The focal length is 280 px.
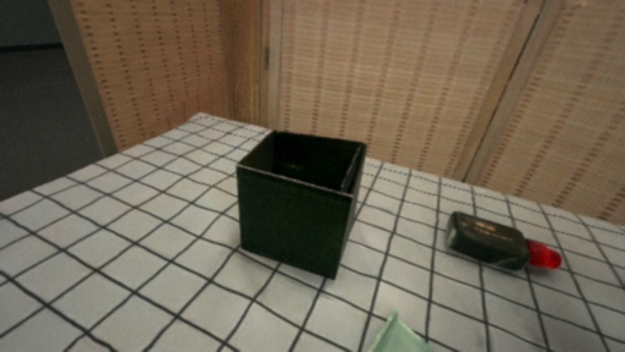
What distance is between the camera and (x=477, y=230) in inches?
11.92

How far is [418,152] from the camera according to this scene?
0.643 metres

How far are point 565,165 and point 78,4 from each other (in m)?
1.034

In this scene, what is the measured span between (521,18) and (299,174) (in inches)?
19.65

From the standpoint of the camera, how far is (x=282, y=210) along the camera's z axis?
237 millimetres

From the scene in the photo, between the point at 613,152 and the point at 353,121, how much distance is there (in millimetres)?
456

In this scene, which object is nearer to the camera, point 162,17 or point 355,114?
point 355,114

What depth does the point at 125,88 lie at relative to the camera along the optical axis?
2.385ft

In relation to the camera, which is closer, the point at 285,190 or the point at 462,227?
the point at 285,190

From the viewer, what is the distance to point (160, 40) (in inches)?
30.47

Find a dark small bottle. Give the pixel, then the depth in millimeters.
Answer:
(459, 230), 299 millimeters

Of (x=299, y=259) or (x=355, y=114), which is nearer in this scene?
(x=299, y=259)

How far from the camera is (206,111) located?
100.5 centimetres

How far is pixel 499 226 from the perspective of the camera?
0.313m

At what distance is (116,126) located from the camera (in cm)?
73.6

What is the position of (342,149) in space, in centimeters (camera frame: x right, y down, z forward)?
(3.1, -2.7, 28.7)

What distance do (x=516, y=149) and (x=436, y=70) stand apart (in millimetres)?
234

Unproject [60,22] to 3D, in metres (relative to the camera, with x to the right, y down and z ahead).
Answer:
(-0.513, -0.312, 0.567)
